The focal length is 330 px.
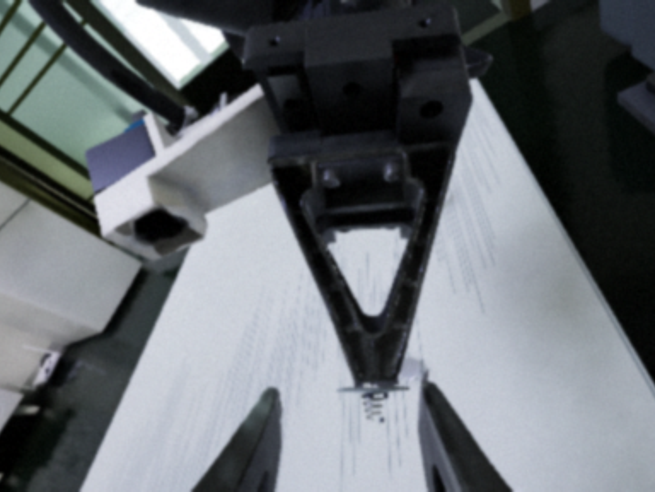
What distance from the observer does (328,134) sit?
11.5 centimetres

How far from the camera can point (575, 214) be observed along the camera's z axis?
77.3 centimetres

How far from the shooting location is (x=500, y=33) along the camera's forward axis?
1.468 meters

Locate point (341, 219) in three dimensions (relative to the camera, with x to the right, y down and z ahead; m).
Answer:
(0.007, -0.011, 0.133)

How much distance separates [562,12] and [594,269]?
123.9cm

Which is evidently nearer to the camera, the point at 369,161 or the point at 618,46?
the point at 369,161

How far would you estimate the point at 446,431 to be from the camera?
72mm

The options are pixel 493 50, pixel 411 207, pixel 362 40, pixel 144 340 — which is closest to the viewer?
pixel 362 40

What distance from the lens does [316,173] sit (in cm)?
10.8

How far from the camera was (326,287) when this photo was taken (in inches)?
4.47

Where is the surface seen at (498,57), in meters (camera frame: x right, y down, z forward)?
(0.747, -0.818, 1.364)

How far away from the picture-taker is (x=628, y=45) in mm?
888

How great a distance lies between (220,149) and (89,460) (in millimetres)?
1824

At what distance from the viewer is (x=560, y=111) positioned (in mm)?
989

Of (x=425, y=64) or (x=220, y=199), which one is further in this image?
(x=220, y=199)

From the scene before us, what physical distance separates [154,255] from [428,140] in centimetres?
12.3

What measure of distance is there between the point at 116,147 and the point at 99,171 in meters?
0.012
